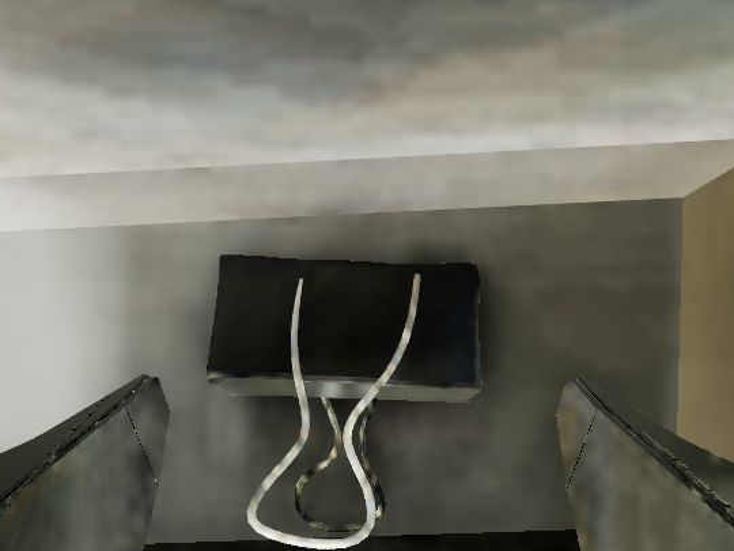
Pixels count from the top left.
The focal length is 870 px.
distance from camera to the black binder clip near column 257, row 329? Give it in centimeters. 16.2 centimeters
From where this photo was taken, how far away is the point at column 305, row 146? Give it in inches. 3.8 inches
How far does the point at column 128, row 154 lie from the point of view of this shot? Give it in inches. 3.8 inches
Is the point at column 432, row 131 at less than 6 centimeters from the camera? no
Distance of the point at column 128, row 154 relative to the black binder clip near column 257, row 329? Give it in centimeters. 7.0 centimeters
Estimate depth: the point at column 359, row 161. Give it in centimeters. 13.1 centimeters
